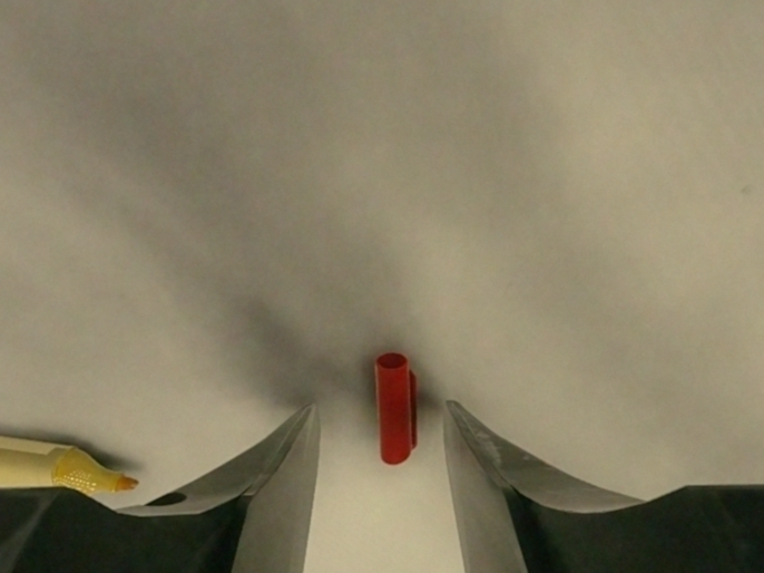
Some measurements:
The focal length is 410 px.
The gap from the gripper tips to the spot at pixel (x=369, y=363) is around 0.5 inches.
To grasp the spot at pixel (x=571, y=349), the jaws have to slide right.
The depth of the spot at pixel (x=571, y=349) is 5.5 inches.
